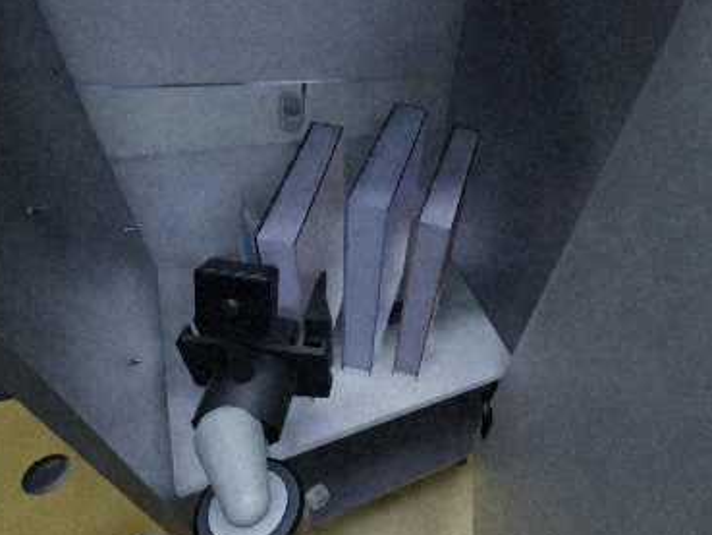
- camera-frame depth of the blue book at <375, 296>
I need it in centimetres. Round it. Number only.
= 42
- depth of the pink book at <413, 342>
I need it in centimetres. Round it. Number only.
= 47
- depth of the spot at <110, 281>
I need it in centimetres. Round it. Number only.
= 43
